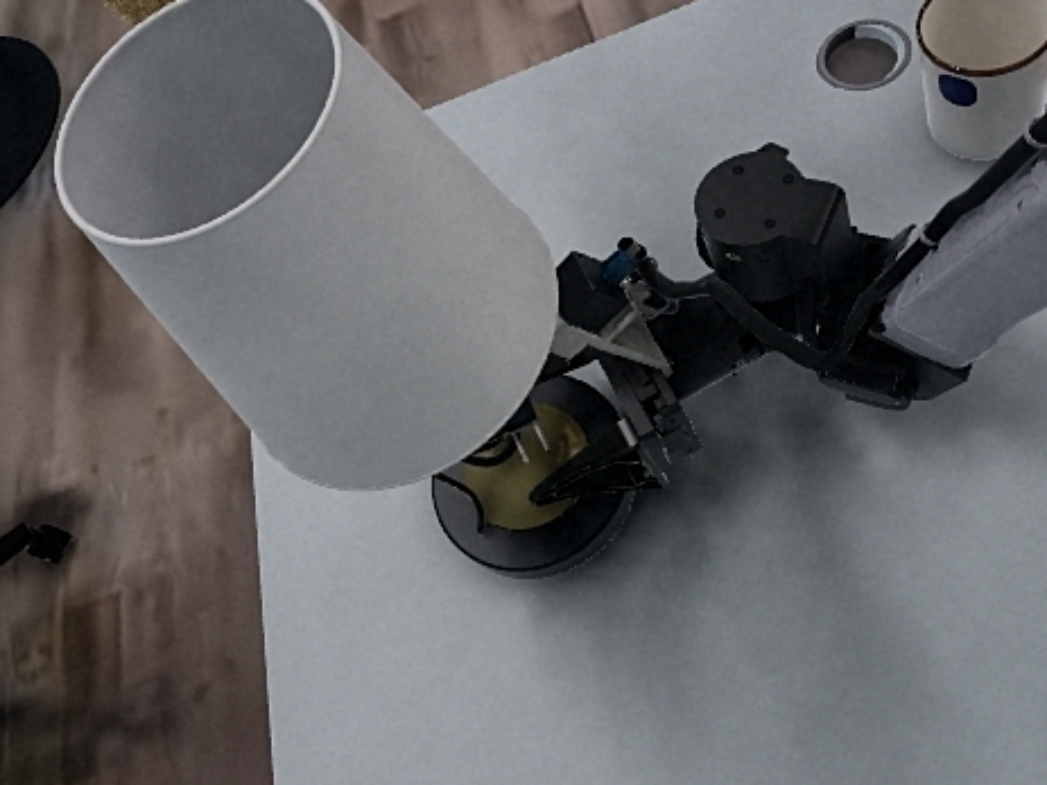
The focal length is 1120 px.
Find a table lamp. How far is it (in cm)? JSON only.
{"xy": [188, 175], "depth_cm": 49.0}
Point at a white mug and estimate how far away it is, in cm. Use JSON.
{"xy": [978, 50], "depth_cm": 71.9}
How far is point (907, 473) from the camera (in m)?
0.64
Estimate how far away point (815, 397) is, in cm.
67.7
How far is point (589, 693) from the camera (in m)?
0.64
